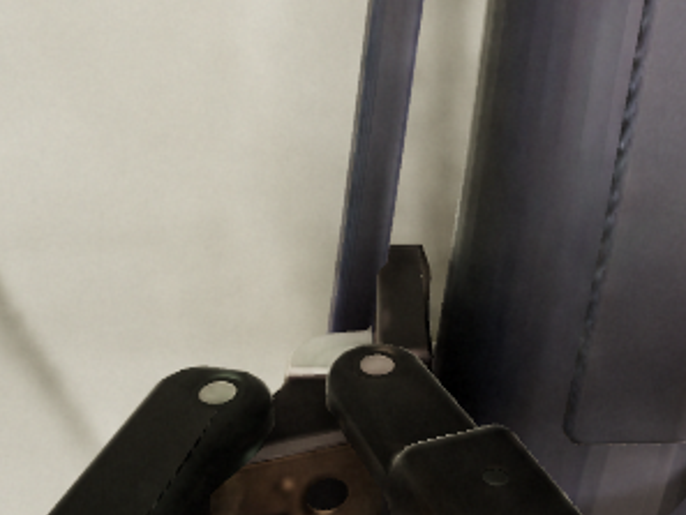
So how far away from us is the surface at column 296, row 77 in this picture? 0.202 m
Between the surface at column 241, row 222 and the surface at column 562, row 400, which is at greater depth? the surface at column 241, row 222
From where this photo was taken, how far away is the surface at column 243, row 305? 0.223 m
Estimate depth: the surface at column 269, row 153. 0.209 m
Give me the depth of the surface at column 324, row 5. 0.196 m
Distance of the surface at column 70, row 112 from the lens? 0.205 m
